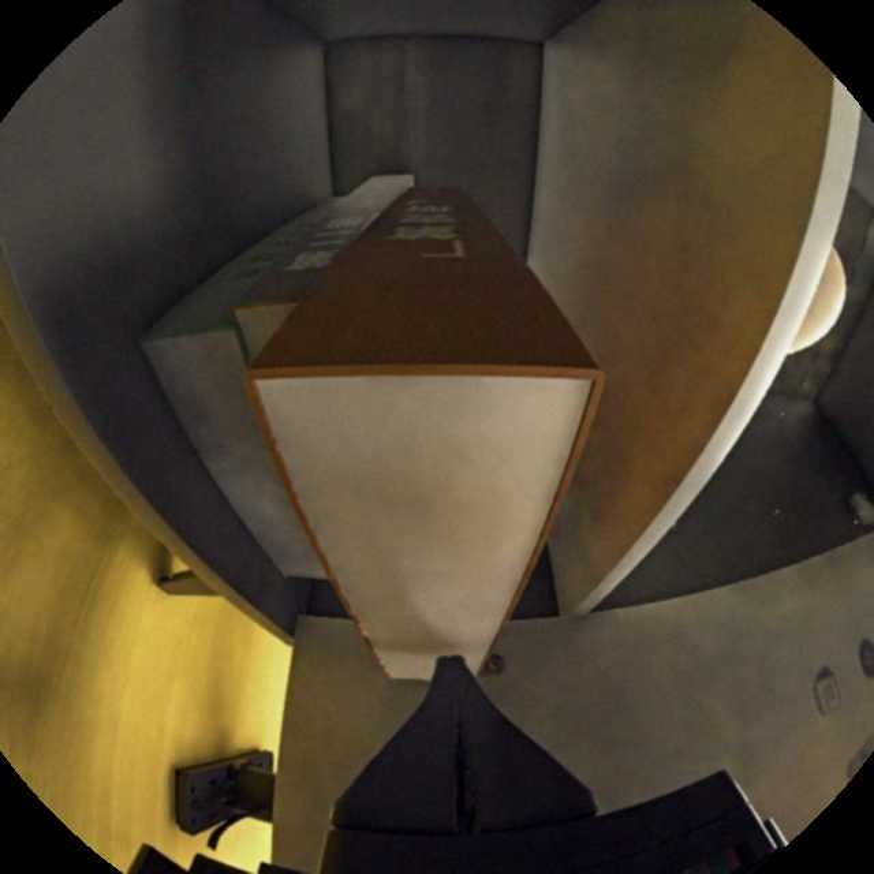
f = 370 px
> Align with pixel (757,653): left or right? Return JSON.
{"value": "right"}
> side-to-side offset of pixel (576,138) from fingertips
Measure in mm. Return JSON. Use signs: + is right.
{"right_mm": 85}
> Which side would I find pixel (526,123) on relative to my fingers, left or right? Return JSON.
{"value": "right"}
